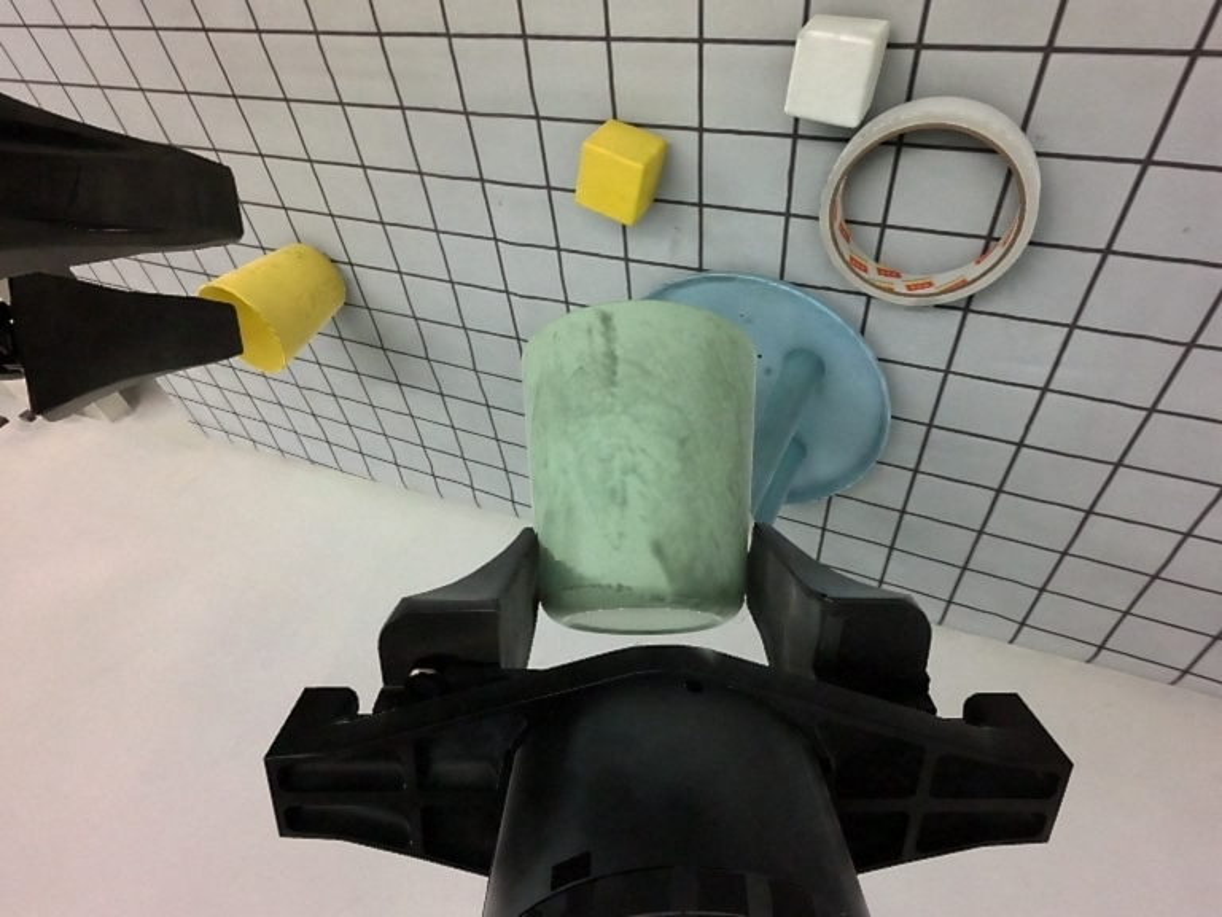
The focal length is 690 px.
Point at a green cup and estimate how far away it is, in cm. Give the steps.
Location: (616, 417)
Edge pixels: (638, 299), (638, 635)
Size in the image = 635 − 299 = 336 px
Actual size ≈ 9.7 cm
Distance = focal length × actual size ÷ size in the image = 690 × 9.7 ÷ 336 = 19.9 cm
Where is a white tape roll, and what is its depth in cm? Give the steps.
Location: (874, 132)
Edge pixels: (930, 97), (930, 307)
Size in the image = 307 − 97 = 210 px
Actual size ≈ 9.3 cm
Distance = focal length × actual size ÷ size in the image = 690 × 9.3 ÷ 210 = 30.6 cm
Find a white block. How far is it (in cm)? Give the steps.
Location: (845, 89)
Edge pixels: (793, 59), (878, 76)
Size in the image = √((878 − 793)² + (76 − 59)²) = 87 px
Actual size ≈ 3.5 cm
Distance = focal length × actual size ÷ size in the image = 690 × 3.5 ÷ 87 = 27.8 cm
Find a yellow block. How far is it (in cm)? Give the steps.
Location: (624, 167)
Edge pixels: (602, 214), (634, 127)
Size in the image = √((634 − 602)² + (214 − 127)²) = 93 px
Actual size ≈ 4.6 cm
Distance = focal length × actual size ÷ size in the image = 690 × 4.6 ÷ 93 = 34.1 cm
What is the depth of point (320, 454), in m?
0.77
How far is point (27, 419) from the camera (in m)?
0.94
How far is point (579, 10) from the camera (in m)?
0.33
